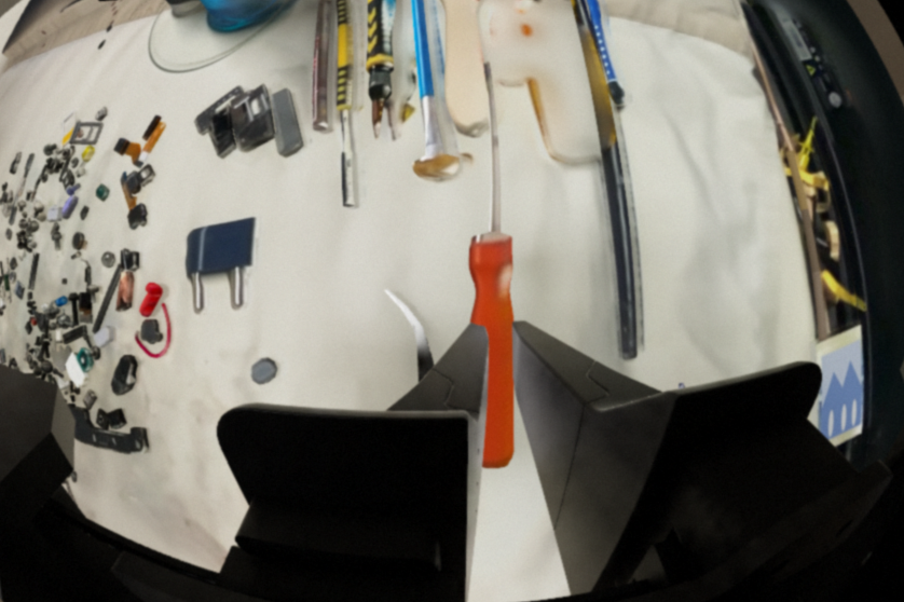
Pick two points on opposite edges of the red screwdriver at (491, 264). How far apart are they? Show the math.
Physical span ~ 1.2 cm
Opposite edges: (468, 265), (512, 264)
Span in pixels = sqrt((512 - 468)**2 + (265 - 264)**2) = 44 px
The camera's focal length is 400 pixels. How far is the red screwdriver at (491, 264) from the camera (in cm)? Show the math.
Depth = focal length * physical span / span in pixels = 400 * 1.2 / 44 = 10.9 cm
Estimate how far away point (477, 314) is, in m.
0.11
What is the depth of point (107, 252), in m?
0.16
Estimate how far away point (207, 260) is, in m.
0.16
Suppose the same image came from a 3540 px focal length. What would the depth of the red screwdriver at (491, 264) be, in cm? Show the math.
Depth = focal length * physical span / span in pixels = 3540 * 1.2 / 44 = 96.5 cm
